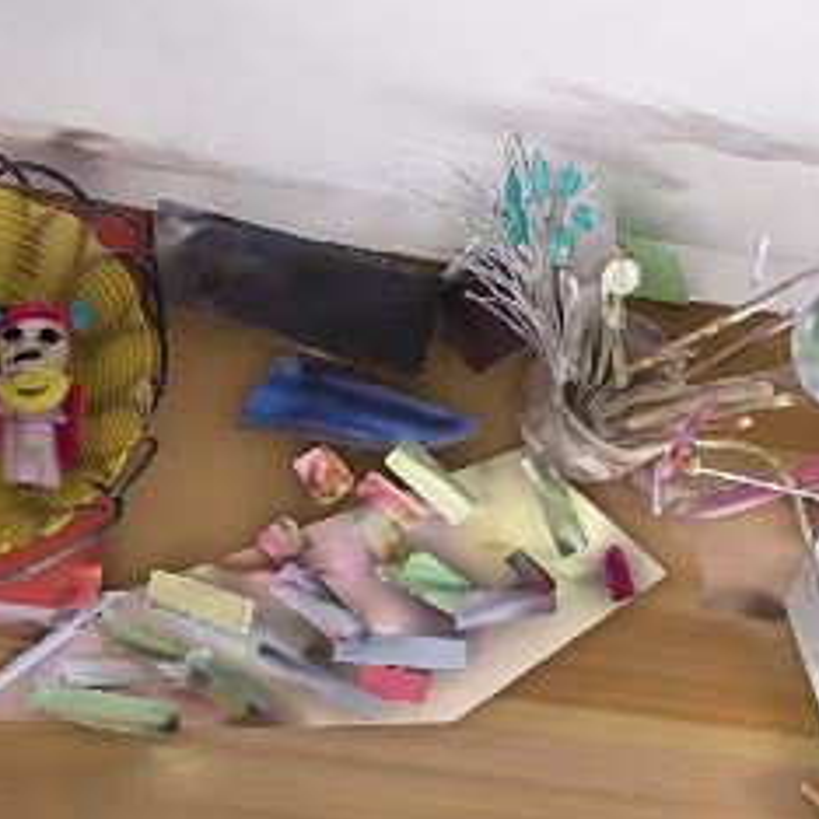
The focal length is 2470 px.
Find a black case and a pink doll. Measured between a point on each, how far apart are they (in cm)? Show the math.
Black case: at (285, 285), depth ≈ 126.4 cm
Pink doll: at (22, 348), depth ≈ 121.9 cm
Offset across the image ≈ 13.0 cm
Depth offset = 126.4 − 121.9 = 4.5 cm
Total distance = √(offset across the image² + depth offset²) = √(13.0² + 4.5²) = 13.8 cm
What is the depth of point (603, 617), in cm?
128.3
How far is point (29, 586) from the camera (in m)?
1.225
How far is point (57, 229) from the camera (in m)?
1.248
